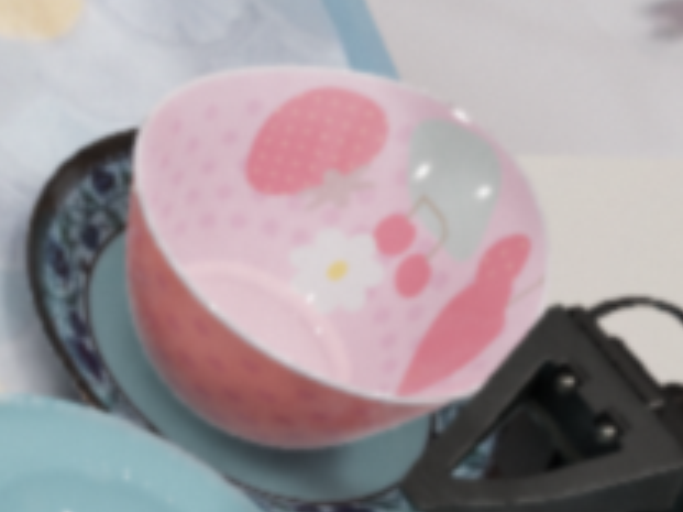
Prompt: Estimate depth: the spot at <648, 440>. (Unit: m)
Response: 1.60

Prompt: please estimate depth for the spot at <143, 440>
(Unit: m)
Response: 1.66

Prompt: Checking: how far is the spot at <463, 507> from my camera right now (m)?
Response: 1.58

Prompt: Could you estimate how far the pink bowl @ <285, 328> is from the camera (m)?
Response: 1.82

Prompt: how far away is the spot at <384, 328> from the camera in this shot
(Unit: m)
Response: 1.81

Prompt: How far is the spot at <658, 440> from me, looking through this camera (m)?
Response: 1.60

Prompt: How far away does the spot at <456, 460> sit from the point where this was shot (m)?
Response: 1.59

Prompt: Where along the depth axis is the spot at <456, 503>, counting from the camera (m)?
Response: 1.58

